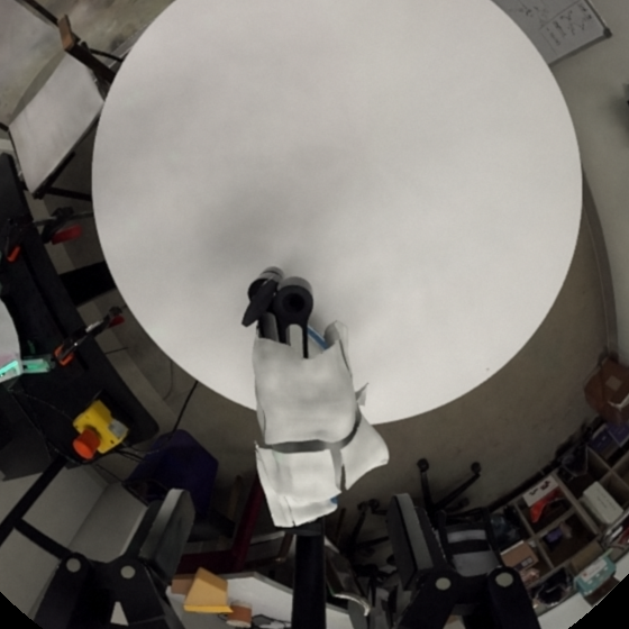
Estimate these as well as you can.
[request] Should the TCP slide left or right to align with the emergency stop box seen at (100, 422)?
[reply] Left.
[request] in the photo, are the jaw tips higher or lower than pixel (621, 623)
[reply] Higher.
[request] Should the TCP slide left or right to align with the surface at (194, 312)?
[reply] Left.
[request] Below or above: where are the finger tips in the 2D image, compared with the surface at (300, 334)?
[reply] Below.
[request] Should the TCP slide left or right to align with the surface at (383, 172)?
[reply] Right.
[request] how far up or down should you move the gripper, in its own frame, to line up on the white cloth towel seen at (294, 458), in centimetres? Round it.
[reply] 5 cm down.
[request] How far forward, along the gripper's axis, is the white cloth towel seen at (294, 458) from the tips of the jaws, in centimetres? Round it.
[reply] About 7 cm.
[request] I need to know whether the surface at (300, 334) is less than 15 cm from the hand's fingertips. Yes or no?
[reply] No.
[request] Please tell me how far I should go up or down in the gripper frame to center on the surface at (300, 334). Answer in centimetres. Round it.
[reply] 3 cm down.
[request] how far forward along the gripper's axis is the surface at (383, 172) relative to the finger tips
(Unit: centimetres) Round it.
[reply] About 33 cm.
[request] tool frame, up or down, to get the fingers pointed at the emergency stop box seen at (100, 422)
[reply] Down.
